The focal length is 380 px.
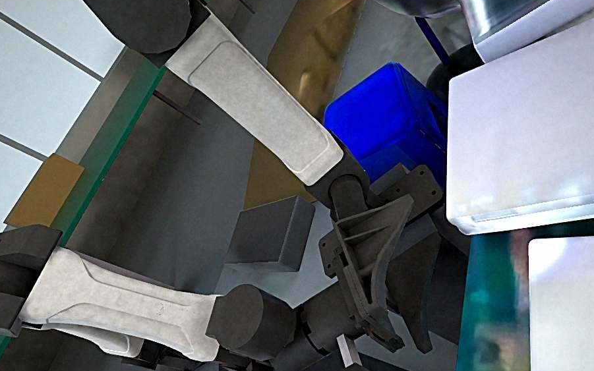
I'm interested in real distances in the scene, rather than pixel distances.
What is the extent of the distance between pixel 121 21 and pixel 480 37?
354 mm

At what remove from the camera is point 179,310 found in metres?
0.395

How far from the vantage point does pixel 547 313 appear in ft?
0.965

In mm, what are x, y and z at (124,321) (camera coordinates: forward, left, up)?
(370, 163, -130)

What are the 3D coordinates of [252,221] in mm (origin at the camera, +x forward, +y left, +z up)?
(1970, 224, -183)

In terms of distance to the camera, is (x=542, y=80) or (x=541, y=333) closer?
(x=541, y=333)

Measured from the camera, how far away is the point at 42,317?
1.126 feet

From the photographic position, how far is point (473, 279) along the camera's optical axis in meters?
0.393

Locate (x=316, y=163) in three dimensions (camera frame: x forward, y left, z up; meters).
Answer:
(0.412, -0.022, 0.024)

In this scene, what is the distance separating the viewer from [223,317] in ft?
1.150

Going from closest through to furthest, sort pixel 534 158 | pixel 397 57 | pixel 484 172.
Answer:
pixel 534 158 → pixel 484 172 → pixel 397 57

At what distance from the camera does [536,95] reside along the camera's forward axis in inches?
13.49

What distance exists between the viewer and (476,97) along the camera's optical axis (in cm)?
39.4

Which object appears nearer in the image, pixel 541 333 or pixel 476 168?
pixel 541 333

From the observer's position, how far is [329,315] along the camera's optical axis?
365 millimetres

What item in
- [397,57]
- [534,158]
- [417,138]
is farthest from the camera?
[397,57]

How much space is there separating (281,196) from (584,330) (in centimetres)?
189.0

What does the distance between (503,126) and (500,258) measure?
13.5 cm

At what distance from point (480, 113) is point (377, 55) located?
6.277 feet

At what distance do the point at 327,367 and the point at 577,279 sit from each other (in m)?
0.643

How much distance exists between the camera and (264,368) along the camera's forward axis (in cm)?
41.0

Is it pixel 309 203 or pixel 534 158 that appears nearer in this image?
pixel 534 158

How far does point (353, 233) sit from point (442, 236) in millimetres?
142
